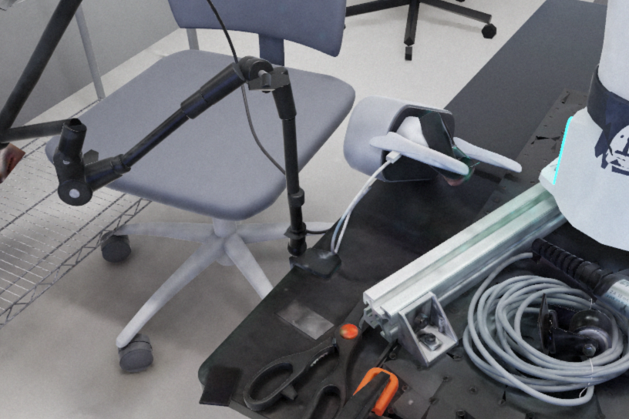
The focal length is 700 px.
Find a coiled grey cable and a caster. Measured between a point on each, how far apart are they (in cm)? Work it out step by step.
Coiled grey cable: at (576, 376), depth ~ 57.5 cm
Caster: at (560, 324), depth ~ 62.5 cm
Difference in the image plane ~ 3.2 cm
Depth difference = 62.5 - 57.5 = 5.0 cm
Distance = sqrt(difference in the image plane**2 + depth difference**2) = sqrt(3.2**2 + 5.0**2) = 5.9 cm
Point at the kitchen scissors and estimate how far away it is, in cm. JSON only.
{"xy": [345, 337], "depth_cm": 63.9}
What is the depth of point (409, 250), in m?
0.752
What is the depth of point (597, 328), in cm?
58.4
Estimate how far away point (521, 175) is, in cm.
83.8
